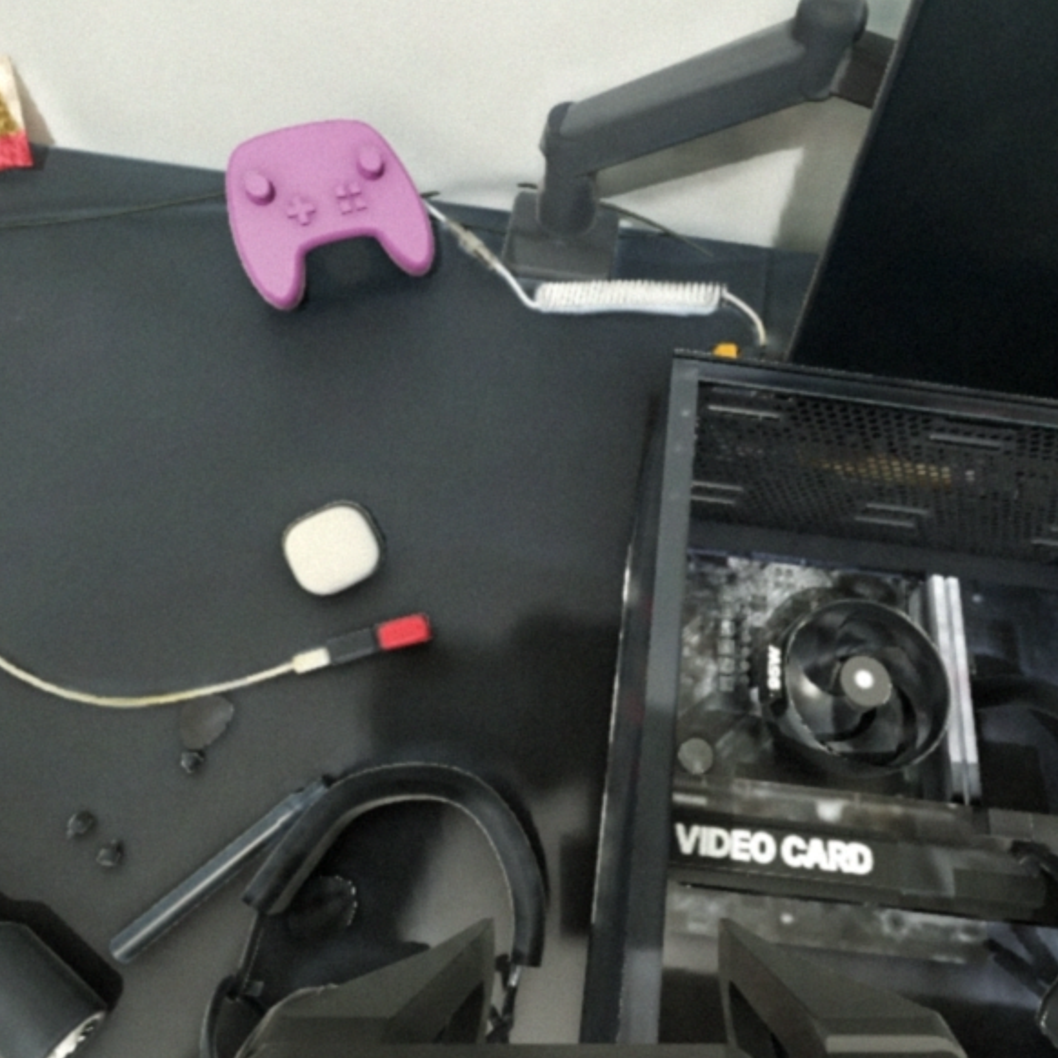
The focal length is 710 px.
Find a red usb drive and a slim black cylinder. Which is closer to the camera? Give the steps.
Red usb drive: at (388, 640), depth ≈ 46.4 cm
Slim black cylinder: at (126, 938), depth ≈ 38.1 cm
Comparison: 38.1 < 46.4
Closer: slim black cylinder
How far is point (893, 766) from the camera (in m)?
0.378
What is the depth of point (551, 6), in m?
0.492
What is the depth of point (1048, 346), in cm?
42.5
